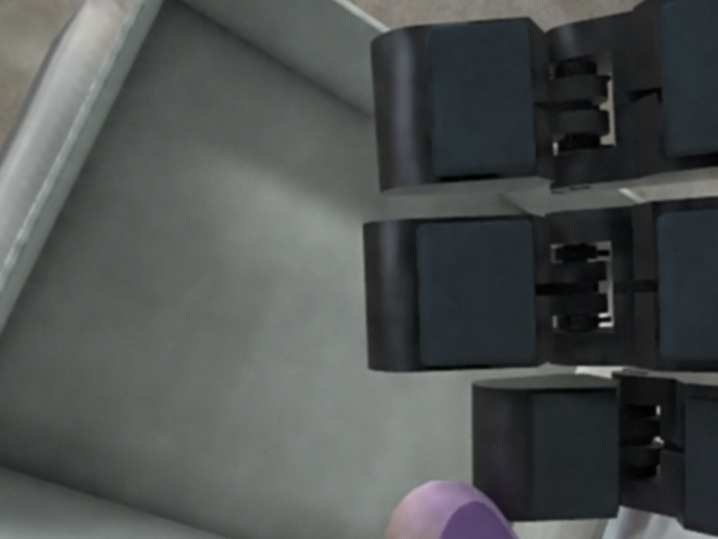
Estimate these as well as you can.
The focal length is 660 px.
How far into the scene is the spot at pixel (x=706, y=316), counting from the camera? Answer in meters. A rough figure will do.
0.10 m
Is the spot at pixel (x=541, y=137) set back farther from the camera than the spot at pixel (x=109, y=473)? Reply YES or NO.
NO
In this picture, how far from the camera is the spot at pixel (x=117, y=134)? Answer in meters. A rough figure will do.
0.26 m
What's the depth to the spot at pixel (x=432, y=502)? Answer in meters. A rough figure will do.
0.11 m
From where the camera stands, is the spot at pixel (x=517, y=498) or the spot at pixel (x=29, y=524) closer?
The spot at pixel (x=517, y=498)
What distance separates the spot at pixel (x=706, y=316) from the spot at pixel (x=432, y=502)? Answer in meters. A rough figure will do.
0.05 m
